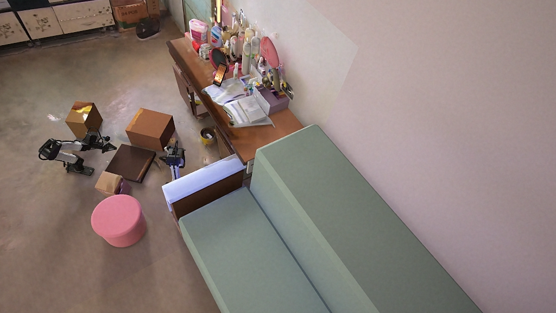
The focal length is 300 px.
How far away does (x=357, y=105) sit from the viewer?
1.677 metres

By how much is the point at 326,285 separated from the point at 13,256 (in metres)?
2.045

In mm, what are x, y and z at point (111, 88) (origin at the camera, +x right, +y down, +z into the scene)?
(-1614, -656, 2922)

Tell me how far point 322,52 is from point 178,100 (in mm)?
1742

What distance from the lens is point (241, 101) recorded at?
2.102 m

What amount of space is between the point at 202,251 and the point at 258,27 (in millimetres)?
1591

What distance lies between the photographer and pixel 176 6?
3449 millimetres

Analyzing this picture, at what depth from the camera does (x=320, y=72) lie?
1.827 m

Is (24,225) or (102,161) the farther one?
(102,161)

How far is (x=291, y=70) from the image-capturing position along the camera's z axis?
2.068m

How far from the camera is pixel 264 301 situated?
5.664 feet

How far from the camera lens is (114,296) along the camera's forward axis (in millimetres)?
1953

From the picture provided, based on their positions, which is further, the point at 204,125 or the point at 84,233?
the point at 204,125

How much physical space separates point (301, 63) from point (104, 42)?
2.507m

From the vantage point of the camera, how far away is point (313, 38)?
5.787 ft

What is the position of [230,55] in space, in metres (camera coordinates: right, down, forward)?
(-0.381, -0.811, 2.414)

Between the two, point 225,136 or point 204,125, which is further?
point 204,125
